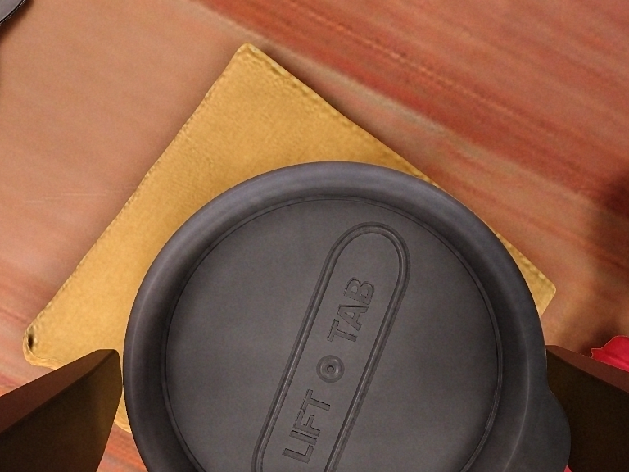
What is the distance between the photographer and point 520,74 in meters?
0.148

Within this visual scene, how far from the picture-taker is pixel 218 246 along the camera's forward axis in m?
0.084

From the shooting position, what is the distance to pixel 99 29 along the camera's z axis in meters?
0.142

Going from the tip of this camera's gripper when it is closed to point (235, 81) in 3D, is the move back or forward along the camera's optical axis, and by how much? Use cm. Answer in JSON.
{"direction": "forward", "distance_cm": 2.3}

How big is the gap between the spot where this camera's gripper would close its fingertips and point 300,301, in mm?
30

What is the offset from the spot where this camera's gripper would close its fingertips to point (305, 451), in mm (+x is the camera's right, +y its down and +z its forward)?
(-4, 8, -22)

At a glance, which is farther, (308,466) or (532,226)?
(532,226)

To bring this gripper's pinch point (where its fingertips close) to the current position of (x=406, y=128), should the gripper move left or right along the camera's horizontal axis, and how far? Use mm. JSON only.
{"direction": "right", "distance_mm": 24}

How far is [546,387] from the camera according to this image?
8.2cm

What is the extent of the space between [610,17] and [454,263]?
0.357 feet

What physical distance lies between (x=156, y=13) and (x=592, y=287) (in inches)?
5.78

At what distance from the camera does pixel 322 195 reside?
84 millimetres

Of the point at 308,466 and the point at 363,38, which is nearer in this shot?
the point at 308,466

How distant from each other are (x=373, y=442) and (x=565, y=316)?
9.0 centimetres

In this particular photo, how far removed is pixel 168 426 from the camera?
3.27 inches

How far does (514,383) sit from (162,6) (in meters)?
0.131

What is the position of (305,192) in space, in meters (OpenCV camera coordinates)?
(-0.001, -0.007, 0.081)

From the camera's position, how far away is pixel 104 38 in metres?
0.142

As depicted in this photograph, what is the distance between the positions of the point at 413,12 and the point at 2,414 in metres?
0.137

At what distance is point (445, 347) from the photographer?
0.086m

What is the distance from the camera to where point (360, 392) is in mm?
85

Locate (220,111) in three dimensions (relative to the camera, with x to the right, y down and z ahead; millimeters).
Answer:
(-25, -33, 132)

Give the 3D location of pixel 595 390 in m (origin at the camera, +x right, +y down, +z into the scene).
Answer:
(0.047, 0.026, 0.089)

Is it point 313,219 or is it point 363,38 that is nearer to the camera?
point 313,219

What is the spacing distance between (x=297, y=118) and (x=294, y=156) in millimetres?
10
